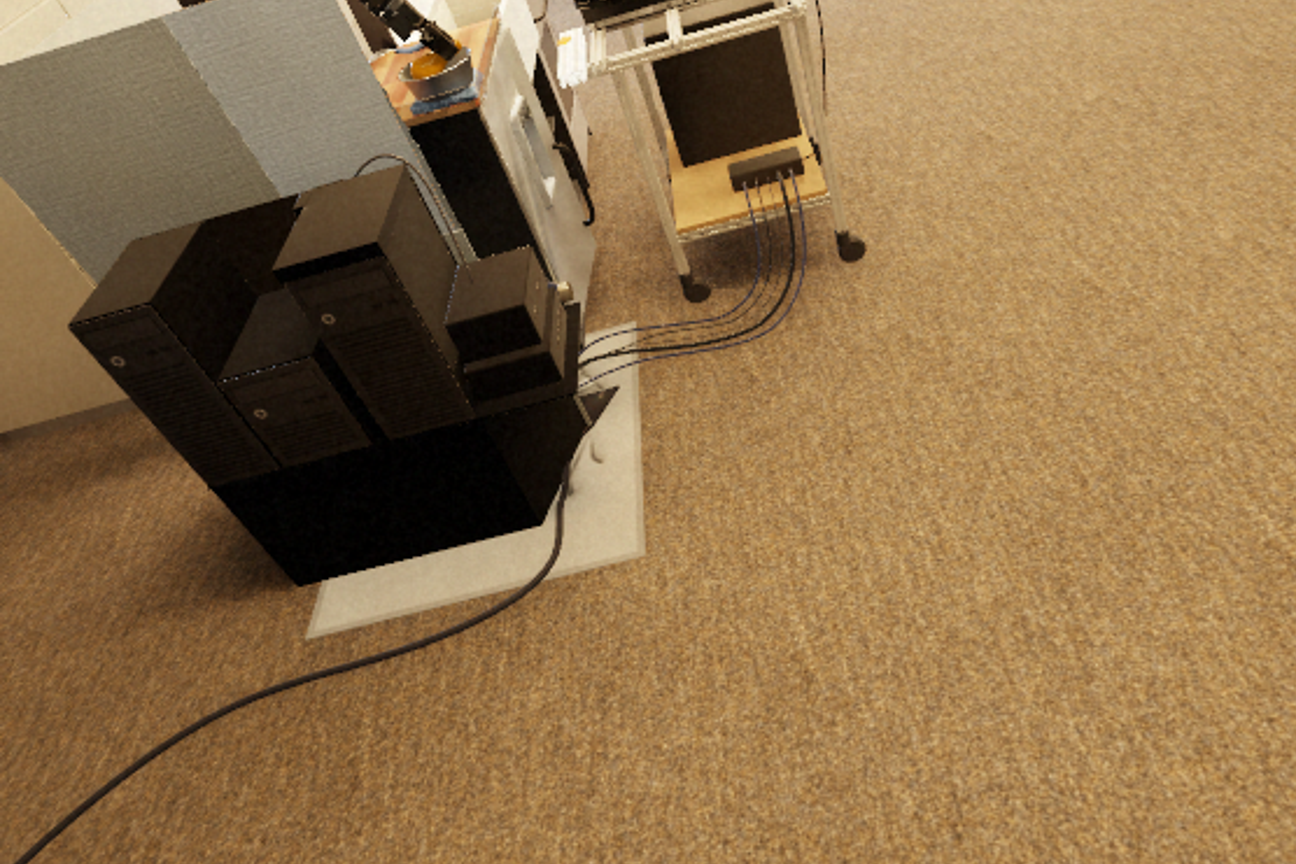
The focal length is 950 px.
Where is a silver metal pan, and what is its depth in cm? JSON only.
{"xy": [439, 82], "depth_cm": 143.3}
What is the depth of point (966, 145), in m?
2.056
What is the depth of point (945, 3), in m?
2.659
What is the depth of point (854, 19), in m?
2.729
